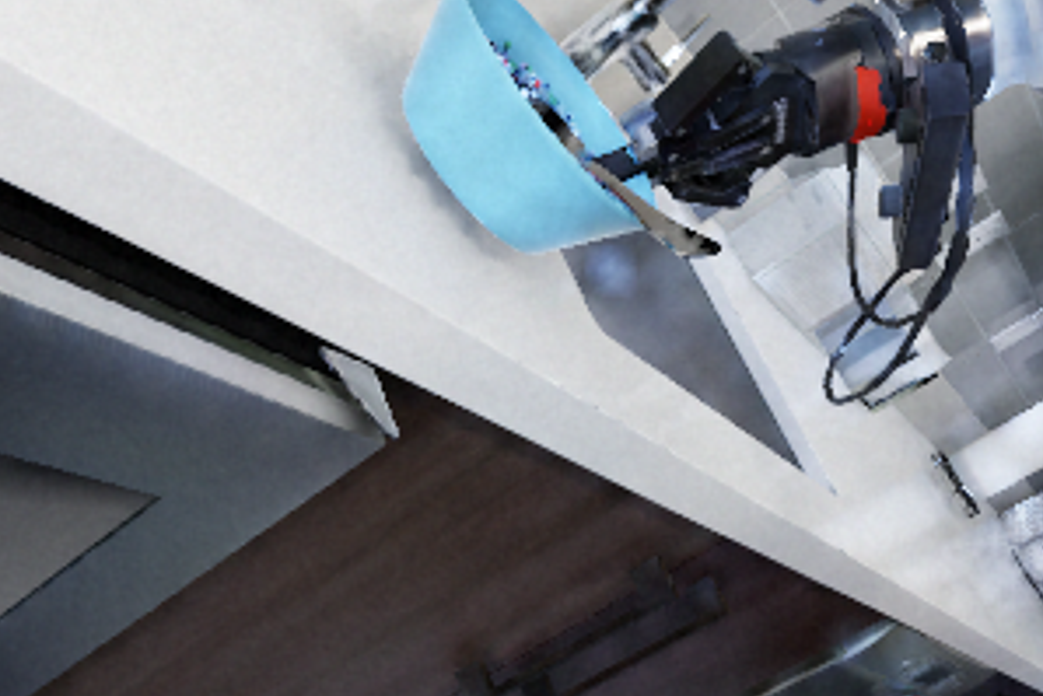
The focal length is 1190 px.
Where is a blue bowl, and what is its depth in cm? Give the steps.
Pixel: (540, 201)
Endpoints: (430, 19), (597, 240)
Size in pixels = √((597 - 430)² + (240 - 19)²) = 277 px
Real size ≈ 14.4 cm
Depth = focal length × real size / size in pixels = 1190 × 14.4 / 277 = 61.9 cm
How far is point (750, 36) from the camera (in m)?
1.349
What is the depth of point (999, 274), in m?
2.035
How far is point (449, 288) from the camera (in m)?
0.596
